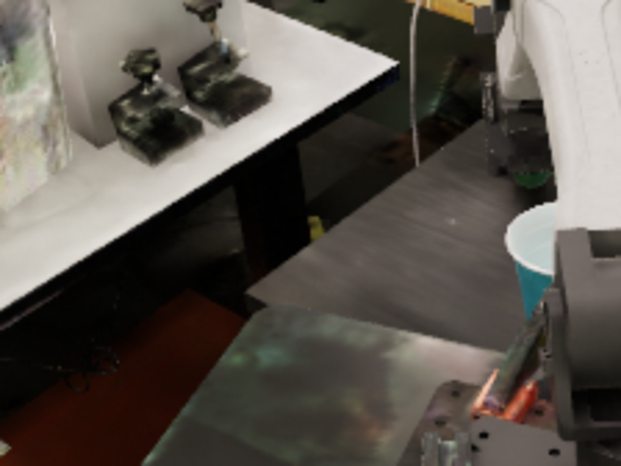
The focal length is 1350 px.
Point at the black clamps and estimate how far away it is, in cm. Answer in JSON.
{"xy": [151, 134], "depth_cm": 160.9}
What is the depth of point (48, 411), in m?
2.22
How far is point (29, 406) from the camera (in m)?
2.24
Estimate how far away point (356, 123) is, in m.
2.83
